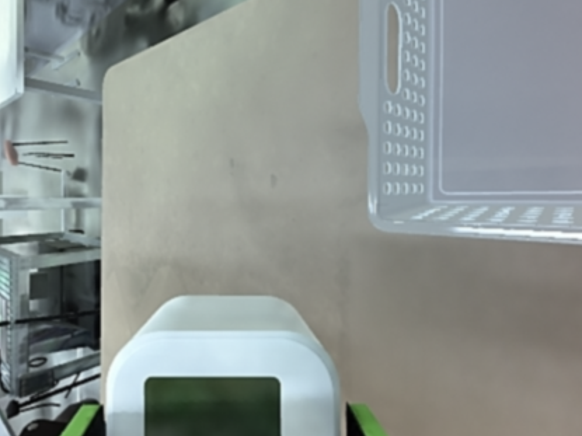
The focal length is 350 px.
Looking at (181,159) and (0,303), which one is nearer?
(181,159)

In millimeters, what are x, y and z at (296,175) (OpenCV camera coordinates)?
(1, -41, 328)

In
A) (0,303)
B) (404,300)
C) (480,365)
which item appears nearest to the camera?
(480,365)

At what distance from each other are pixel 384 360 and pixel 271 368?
0.208 meters

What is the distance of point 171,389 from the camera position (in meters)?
0.106

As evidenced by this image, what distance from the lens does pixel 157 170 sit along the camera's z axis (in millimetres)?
455

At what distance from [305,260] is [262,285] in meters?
0.059

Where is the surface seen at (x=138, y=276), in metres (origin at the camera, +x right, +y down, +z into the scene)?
(-0.232, 0.086, 0.497)

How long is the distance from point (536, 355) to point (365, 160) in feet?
0.526

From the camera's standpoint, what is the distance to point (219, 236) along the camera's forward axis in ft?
1.284

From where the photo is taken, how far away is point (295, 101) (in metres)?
0.323

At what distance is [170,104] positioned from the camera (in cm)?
43.1

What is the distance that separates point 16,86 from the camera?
0.861m

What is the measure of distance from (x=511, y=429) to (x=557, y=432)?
23 mm

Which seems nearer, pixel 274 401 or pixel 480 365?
pixel 274 401

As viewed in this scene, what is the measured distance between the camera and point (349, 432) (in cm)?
12.7

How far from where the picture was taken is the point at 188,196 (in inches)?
16.51

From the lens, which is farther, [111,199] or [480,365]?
[111,199]

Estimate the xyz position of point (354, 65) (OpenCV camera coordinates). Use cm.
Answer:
(4.8, -12.7, 28.9)

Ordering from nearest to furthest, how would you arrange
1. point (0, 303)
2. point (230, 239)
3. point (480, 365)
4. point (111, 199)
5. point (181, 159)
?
point (480, 365) → point (230, 239) → point (181, 159) → point (111, 199) → point (0, 303)

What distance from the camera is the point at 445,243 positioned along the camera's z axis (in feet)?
0.864

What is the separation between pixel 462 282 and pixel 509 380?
0.202 ft

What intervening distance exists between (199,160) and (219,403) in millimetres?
334
